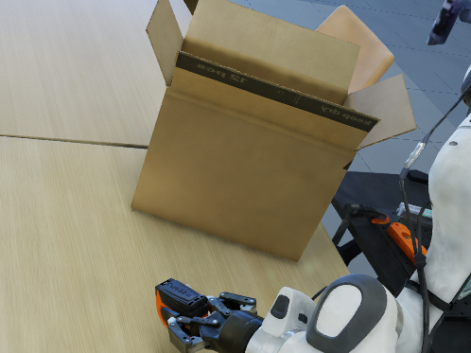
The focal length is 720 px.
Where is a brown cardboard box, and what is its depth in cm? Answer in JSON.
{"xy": [234, 75], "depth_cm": 111.1}
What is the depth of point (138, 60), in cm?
181.8
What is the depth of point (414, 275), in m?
0.96
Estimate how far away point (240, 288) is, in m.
1.27
